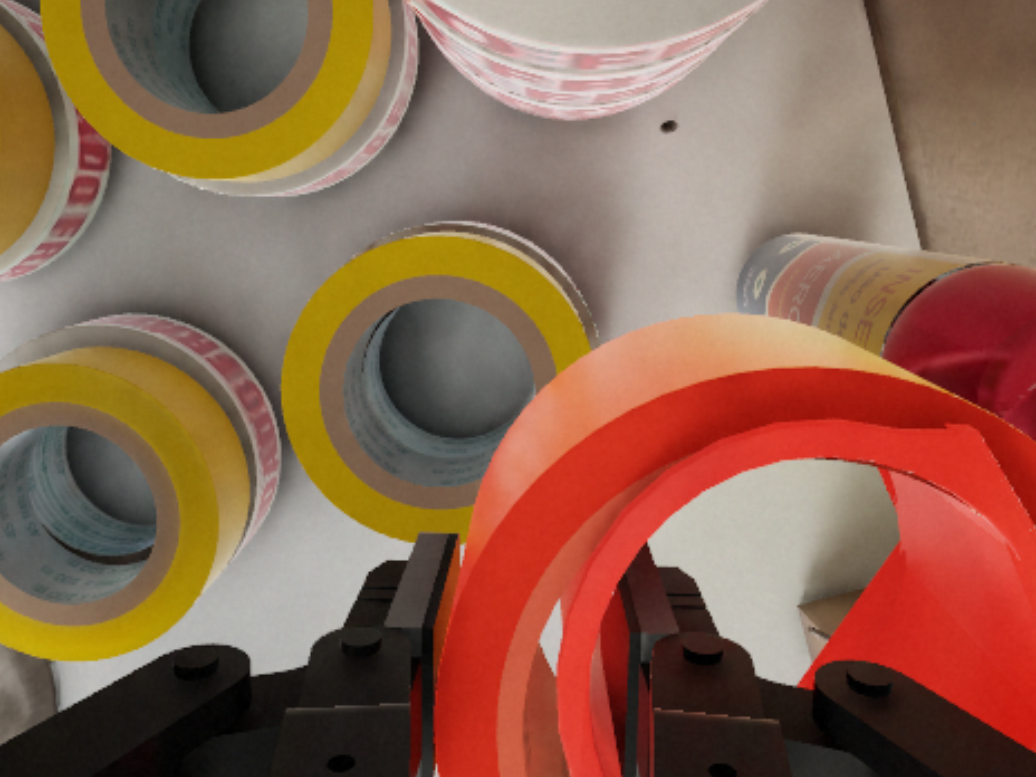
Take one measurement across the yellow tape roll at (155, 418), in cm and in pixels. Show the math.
Real size: about 12.9 cm
Edges: (35, 361), (131, 651)
Size in pixels = sqrt((131 - 35)^2 + (651 - 361)^2) = 305 px
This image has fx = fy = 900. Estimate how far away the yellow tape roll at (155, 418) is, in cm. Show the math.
Depth = focal length * real size / size in pixels = 900 * 12.9 / 305 = 38.1 cm
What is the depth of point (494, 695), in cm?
11.9
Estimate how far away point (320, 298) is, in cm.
35.8
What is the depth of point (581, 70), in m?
0.261
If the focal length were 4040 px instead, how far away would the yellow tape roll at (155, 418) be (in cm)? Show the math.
Depth = focal length * real size / size in pixels = 4040 * 12.9 / 305 = 170.9 cm
